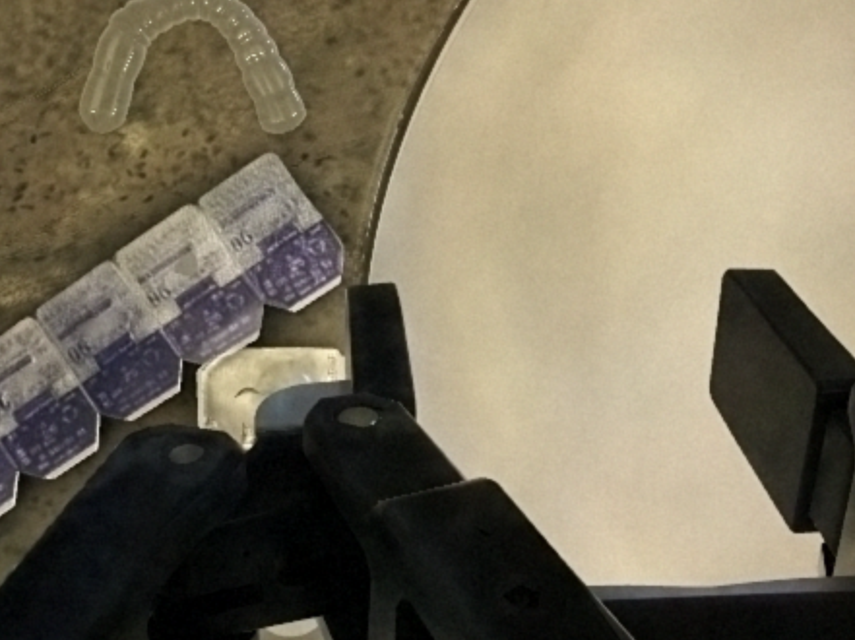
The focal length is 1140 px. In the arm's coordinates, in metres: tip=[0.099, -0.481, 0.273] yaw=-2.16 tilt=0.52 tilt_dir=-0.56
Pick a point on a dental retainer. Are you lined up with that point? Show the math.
Dental retainer: pixel (268, 86)
Going straight down, the gripper lands at: (443, 381)
Gap right in the picture ~ -0.056 m
Gap up in the picture ~ 0.090 m
Picture right, in the arm's axes = (cos(yaw), sin(yaw)) = (cos(-2.16), sin(-2.16)) = (-0.556, -0.831)
Picture up, in the arm's axes = (-sin(yaw), cos(yaw)) = (0.831, -0.556)
Move = gap right * picture right + gap up * picture up = -0.056 * (-0.556, -0.831) + 0.090 * (0.831, -0.556) = (0.106, -0.004) m
New position = tip + move = (0.099, -0.481) + (0.106, -0.004) = (0.205, -0.485) m
Length of the move = sqrt(0.106**2 + (-0.004)**2) = 0.106 m
Lined up (within 0.02 m)? 0.106 >= 0.02, so no
